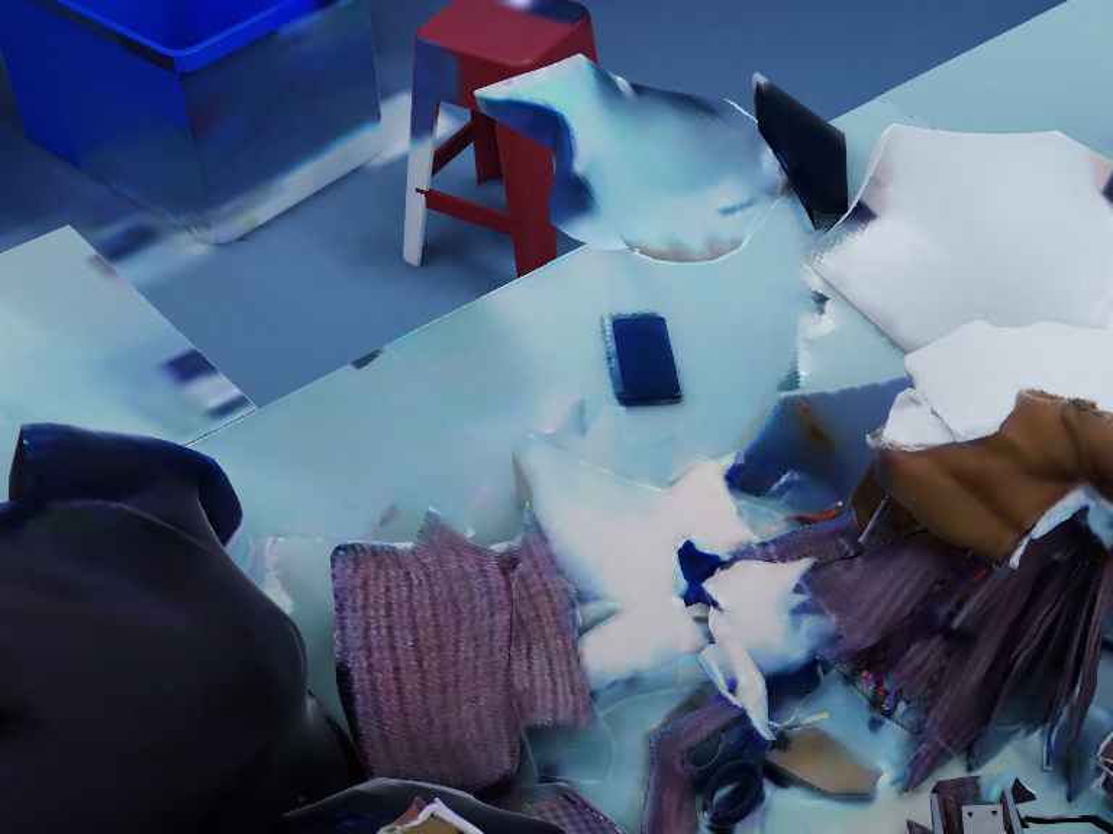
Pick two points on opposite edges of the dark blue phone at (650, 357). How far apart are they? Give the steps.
True size ~ 6.3 cm
Edge pixels: (619, 363), (672, 354)
Size in pixels = sqrt((672 - 619)**2 + (363 - 354)**2) = 54 px
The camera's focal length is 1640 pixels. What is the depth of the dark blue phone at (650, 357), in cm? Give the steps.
Distance from the camera = focal length * true size / size in pixels = 1640 * 6.3 / 54 = 191.3 cm
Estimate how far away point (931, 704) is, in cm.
151.0
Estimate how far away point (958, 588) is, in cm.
151.7
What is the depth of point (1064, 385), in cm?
153.1
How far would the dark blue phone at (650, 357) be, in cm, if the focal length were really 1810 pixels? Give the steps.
Distance from the camera = focal length * true size / size in pixels = 1810 * 6.3 / 54 = 211.2 cm
